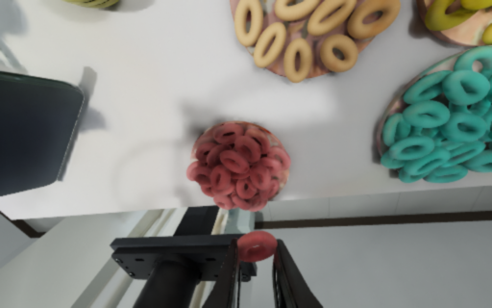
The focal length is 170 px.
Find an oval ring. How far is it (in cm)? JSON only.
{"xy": [249, 4], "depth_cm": 10.1}
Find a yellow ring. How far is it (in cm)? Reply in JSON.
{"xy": [435, 17], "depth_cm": 9.4}
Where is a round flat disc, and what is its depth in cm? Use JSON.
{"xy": [209, 136], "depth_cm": 15.6}
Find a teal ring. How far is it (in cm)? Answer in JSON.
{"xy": [392, 125], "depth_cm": 12.5}
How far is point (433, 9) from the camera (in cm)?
9.4
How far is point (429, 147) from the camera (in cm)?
12.2
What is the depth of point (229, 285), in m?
0.07
